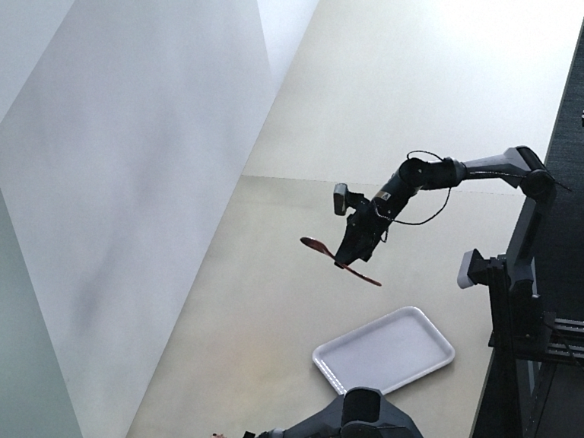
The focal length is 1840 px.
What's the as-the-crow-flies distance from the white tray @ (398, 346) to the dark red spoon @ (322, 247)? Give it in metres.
0.56
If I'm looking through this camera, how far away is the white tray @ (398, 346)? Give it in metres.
3.87
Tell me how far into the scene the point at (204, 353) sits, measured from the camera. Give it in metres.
3.95
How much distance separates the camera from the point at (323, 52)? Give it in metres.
4.70
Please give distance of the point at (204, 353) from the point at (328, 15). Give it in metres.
1.23
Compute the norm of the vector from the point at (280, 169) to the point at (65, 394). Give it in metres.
1.77
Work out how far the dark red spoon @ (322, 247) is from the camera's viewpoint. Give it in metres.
3.38
